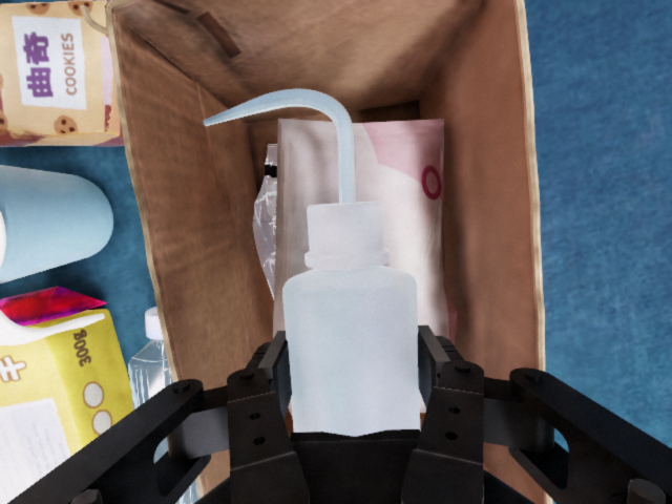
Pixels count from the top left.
In terms of distance to the camera, between point (67,337) and point (183,156) the larger belongs to point (67,337).
From where the picture was taken, point (84,360) is about 10.3 inches away.
Of point (561,61) and point (289,218), the one farther from the camera is point (561,61).
